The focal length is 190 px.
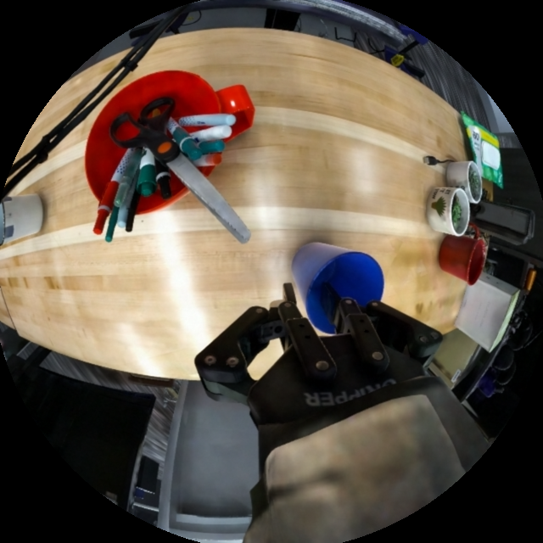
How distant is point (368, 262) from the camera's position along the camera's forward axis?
0.167 metres

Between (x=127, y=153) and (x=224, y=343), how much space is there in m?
0.203

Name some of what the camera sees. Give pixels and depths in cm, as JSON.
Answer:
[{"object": "red mug", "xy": [467, 261], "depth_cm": 20.7}, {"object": "white box", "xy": [484, 301], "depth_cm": 26.8}, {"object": "scissors", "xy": [155, 142], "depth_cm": 10.7}, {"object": "black pen", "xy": [129, 226], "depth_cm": 11.2}]

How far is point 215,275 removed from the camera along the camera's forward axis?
0.235 metres

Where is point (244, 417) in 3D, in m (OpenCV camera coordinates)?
(-0.186, 1.011, 1.069)

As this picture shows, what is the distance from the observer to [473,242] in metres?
0.200

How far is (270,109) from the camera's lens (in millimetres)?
177

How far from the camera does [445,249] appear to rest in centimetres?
25.6

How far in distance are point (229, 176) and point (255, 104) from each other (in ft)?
0.334

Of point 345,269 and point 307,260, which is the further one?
point 345,269

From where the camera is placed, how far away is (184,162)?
114 millimetres

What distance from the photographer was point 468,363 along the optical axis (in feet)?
1.843

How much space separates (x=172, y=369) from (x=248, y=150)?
0.352 meters

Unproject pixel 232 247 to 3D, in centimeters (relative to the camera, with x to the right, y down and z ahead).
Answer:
(-4.7, -2.9, 22.6)

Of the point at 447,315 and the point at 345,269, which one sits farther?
the point at 447,315

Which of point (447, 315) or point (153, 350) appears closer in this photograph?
point (153, 350)

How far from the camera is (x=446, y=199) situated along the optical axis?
0.643ft

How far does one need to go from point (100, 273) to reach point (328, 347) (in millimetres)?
308
